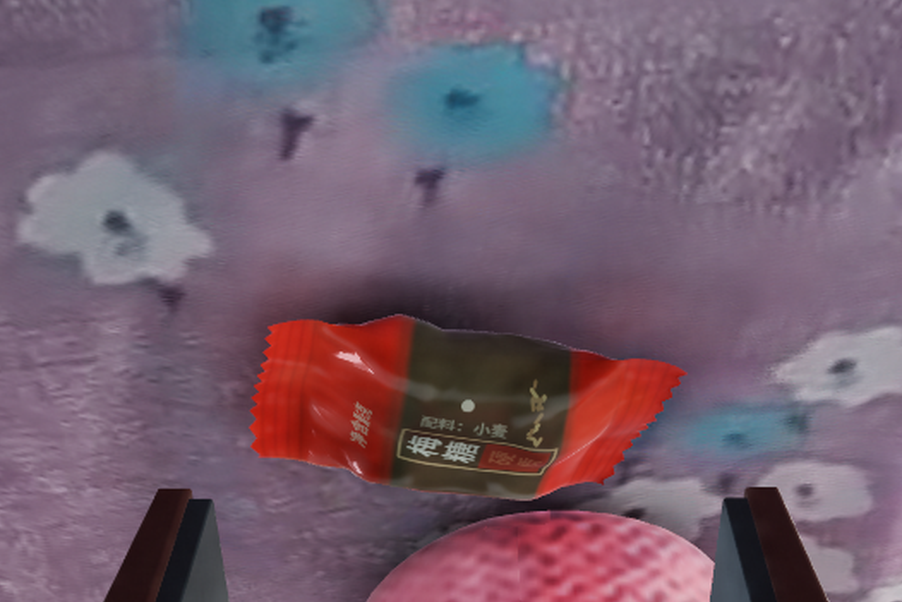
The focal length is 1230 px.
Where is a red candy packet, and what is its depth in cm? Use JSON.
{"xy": [378, 405], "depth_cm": 18.4}
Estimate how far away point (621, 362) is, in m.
0.18
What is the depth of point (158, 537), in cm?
15.1
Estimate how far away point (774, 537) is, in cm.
15.1
